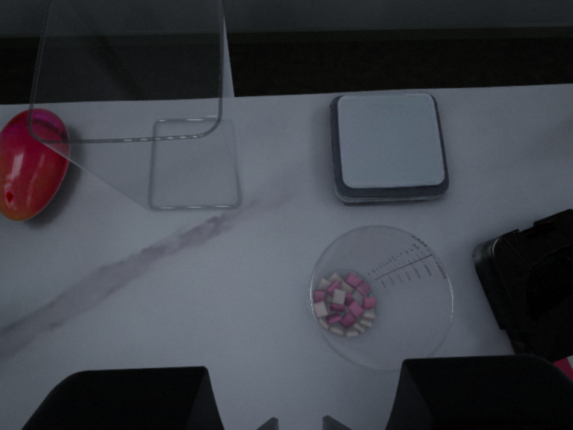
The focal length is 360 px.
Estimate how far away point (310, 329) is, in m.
0.352
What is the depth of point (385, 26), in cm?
122.9
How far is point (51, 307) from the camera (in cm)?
35.9
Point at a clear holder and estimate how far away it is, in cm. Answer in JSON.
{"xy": [175, 103], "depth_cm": 38.8}
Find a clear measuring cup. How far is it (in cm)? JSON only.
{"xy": [394, 339], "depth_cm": 27.1}
